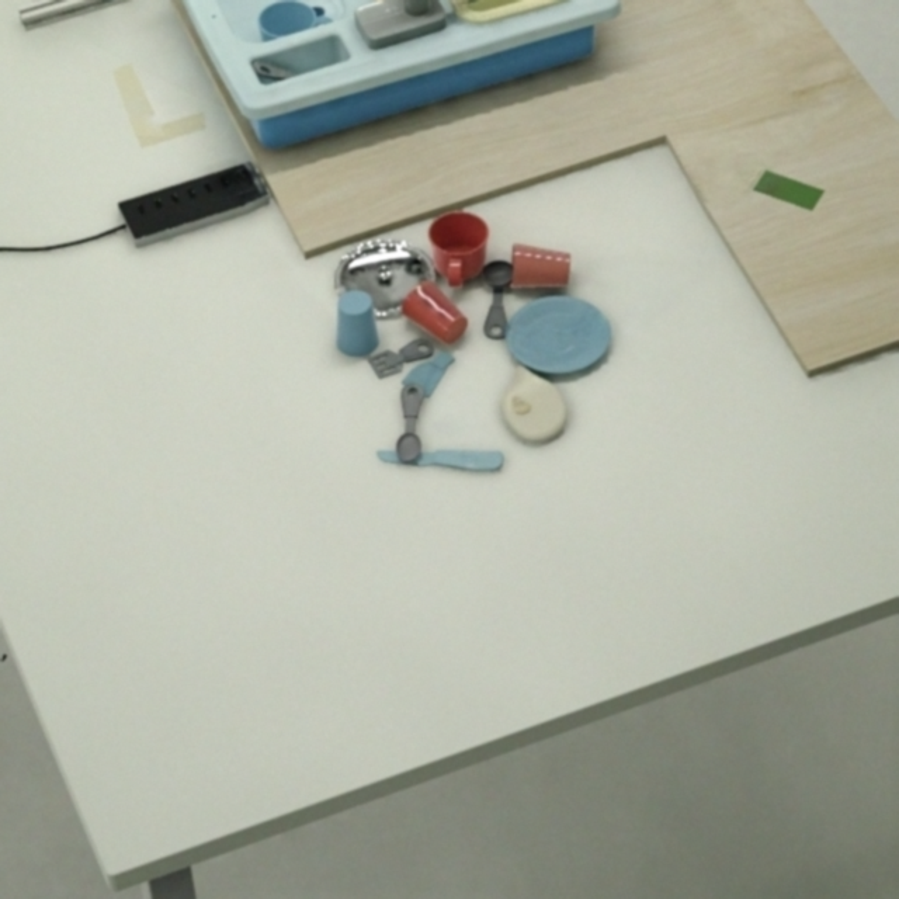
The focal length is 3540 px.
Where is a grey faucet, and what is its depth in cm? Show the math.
Location: (381, 23)
Opposite edges: (358, 31), (443, 7)
Size in pixels = sqrt((443 - 358)**2 + (31 - 7)**2) = 88 px
True size ~ 8.8 cm
Distance = focal length * true size / size in pixels = 3540 * 8.8 / 88 = 354.0 cm
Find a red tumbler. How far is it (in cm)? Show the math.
Location: (423, 295)
Opposite edges: (410, 290), (457, 338)
Size in pixels = sqrt((457 - 410)**2 + (338 - 290)**2) = 67 px
True size ~ 6.3 cm
Distance = focal length * true size / size in pixels = 3540 * 6.3 / 67 = 332.9 cm
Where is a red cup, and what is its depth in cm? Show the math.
Location: (461, 257)
Opposite edges: (431, 249), (487, 249)
Size in pixels = 487 - 431 = 56 px
True size ~ 5.3 cm
Distance = focal length * true size / size in pixels = 3540 * 5.3 / 56 = 335.0 cm
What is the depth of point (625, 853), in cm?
385.1
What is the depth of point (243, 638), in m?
3.131
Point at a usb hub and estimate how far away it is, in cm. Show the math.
Location: (173, 221)
Opposite edges: (126, 226), (262, 183)
Size in pixels = sqrt((262 - 126)**2 + (226 - 183)**2) = 143 px
True size ~ 14.2 cm
Distance = focal length * true size / size in pixels = 3540 * 14.2 / 143 = 351.5 cm
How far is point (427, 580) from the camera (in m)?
3.165
